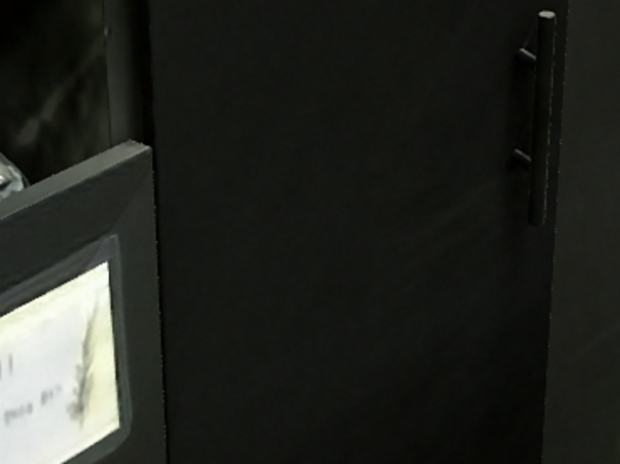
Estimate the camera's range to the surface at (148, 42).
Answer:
3.8 feet.
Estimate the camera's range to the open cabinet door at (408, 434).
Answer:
4.6 feet.
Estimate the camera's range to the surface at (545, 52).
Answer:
4.2 feet.
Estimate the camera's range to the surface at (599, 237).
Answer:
5.6 feet.
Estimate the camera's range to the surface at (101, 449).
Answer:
4.1 feet.
